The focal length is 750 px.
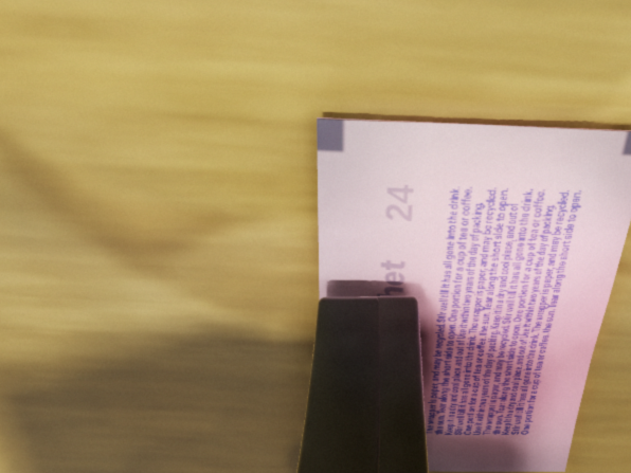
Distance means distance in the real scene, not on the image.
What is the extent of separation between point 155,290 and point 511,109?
0.160 feet

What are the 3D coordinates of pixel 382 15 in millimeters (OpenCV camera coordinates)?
(7, -22, 74)

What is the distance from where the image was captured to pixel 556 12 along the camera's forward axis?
2.84 inches

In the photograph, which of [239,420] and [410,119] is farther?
[239,420]

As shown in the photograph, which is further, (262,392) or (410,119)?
(262,392)

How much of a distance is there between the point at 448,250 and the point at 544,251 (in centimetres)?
1.1

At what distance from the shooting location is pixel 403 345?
0.077 meters

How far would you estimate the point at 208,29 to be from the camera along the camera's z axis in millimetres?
77

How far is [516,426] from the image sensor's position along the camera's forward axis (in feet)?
0.334

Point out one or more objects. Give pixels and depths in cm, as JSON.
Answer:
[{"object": "pink packet", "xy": [519, 203], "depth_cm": 8.1}]

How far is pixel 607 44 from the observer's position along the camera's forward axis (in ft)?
0.241

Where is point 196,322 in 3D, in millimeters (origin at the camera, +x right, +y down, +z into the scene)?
(-15, 11, 98)

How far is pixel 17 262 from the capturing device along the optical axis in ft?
0.311

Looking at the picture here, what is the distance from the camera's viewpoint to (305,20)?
0.075 meters

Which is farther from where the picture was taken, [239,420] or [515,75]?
[239,420]

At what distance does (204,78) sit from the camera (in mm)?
80
